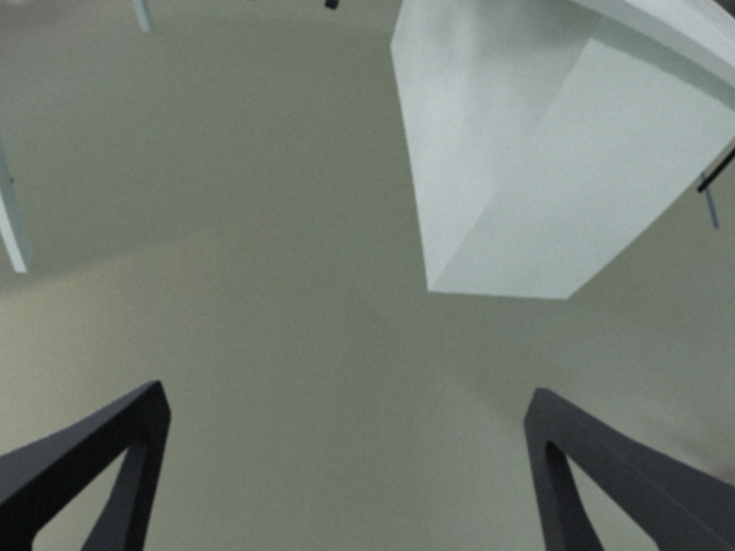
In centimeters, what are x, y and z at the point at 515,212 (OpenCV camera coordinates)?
(26.6, -11.2, 73.2)

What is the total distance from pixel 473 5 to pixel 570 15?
38.2 centimetres

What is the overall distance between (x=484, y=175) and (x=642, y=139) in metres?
0.286

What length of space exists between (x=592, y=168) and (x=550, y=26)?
9.61 inches

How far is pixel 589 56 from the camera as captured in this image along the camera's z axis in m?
0.447

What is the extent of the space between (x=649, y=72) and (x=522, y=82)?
0.202m

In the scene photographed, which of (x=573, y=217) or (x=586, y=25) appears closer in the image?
(x=586, y=25)

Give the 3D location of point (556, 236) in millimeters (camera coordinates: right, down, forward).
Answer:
(381, -76, 804)

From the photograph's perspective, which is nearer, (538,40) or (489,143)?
(538,40)

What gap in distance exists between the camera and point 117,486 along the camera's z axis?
0.084 m

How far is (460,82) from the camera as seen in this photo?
840 millimetres

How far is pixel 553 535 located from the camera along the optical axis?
3.38 inches

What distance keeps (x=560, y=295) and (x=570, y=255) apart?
20.0 cm

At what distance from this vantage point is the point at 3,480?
4.6 centimetres

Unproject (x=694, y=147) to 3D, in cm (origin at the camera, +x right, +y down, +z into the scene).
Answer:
(57.6, -21.6, 57.5)

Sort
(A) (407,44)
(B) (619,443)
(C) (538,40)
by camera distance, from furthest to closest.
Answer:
1. (A) (407,44)
2. (C) (538,40)
3. (B) (619,443)

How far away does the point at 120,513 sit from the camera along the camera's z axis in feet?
0.260

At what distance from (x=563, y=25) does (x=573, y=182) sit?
27.5cm

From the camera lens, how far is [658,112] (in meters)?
0.518

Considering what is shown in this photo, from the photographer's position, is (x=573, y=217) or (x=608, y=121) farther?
(x=573, y=217)

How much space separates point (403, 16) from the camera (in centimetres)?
133.5

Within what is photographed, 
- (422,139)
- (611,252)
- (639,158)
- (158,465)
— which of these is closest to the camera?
(158,465)

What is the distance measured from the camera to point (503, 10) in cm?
63.6
